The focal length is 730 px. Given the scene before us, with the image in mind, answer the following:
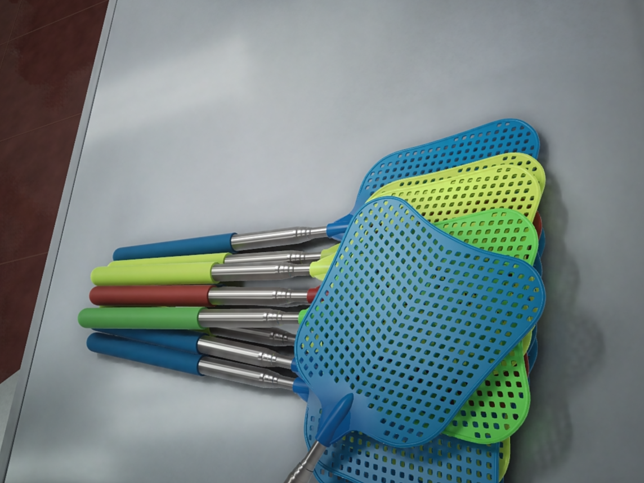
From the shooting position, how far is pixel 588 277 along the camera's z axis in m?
0.330

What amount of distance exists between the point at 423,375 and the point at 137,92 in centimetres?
34.9

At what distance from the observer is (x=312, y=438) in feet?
1.147

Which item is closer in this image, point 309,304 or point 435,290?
point 435,290

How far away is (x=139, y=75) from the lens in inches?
22.19

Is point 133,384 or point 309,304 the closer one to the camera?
point 309,304

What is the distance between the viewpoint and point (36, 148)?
1915mm

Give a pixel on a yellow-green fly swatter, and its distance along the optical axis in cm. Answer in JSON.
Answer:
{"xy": [482, 173], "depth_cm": 36.0}

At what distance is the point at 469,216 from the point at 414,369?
0.078 metres

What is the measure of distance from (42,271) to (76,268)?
1276 mm

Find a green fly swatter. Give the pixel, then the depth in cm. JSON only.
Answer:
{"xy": [90, 318], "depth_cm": 43.0}

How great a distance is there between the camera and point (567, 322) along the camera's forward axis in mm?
325

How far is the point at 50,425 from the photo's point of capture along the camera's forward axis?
0.446 meters

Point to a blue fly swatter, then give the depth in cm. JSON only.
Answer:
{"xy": [370, 481], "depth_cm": 31.8}

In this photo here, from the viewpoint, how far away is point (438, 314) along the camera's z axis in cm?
33.4

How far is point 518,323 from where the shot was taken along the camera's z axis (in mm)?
302

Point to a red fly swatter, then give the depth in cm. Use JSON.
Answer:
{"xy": [191, 299], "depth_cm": 40.8}

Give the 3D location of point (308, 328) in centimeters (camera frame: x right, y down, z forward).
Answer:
(-0.7, 4.2, 35.2)

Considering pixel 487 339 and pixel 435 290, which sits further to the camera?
pixel 435 290

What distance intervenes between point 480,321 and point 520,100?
0.141 metres

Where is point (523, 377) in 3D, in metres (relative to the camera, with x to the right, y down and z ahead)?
(0.084, 0.056, 0.300)
